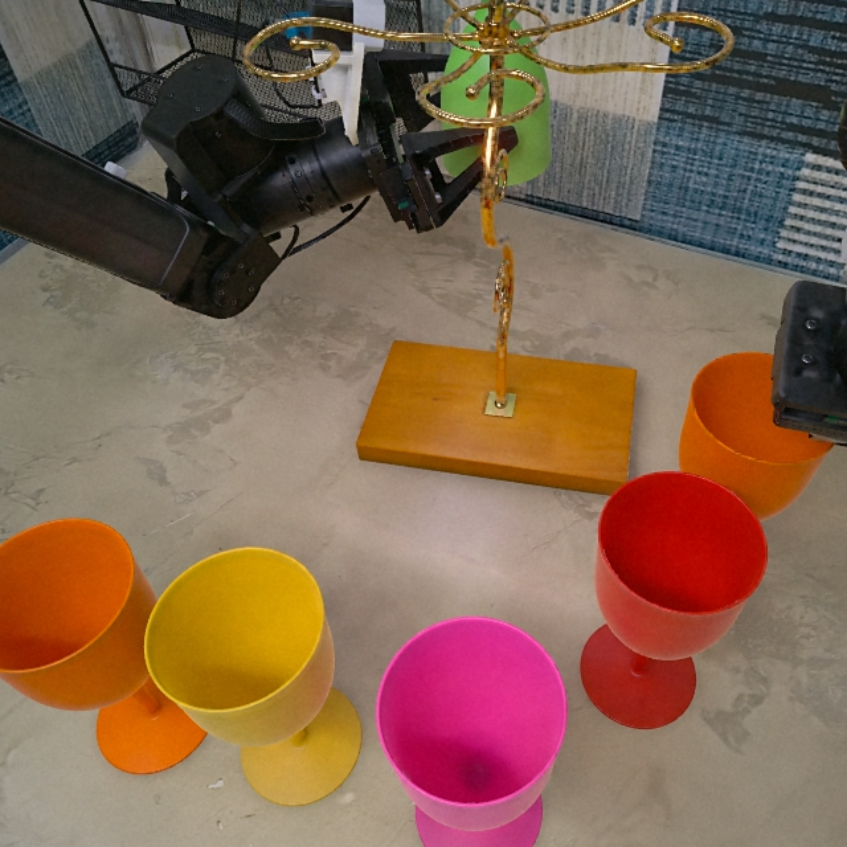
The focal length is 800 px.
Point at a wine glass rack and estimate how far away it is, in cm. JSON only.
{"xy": [420, 384], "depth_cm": 66.6}
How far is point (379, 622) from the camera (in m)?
0.552
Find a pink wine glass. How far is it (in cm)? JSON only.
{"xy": [495, 747], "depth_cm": 42.7}
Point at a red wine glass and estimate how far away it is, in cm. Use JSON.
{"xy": [674, 549], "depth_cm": 46.7}
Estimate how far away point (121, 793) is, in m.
0.485
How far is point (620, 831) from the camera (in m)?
0.464
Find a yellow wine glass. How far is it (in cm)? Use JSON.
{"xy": [249, 658], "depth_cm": 44.9}
